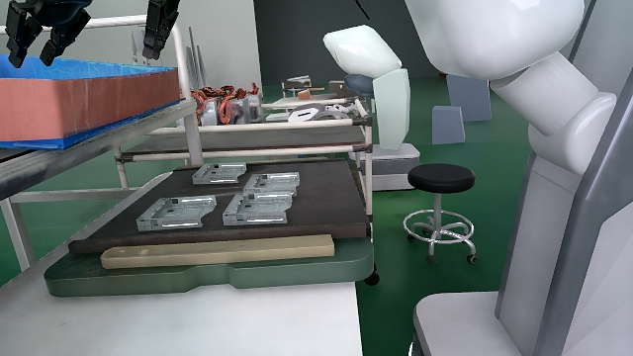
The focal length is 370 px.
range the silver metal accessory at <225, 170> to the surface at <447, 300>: 74.2cm
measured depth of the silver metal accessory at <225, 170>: 105.6cm
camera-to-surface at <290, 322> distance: 50.3cm
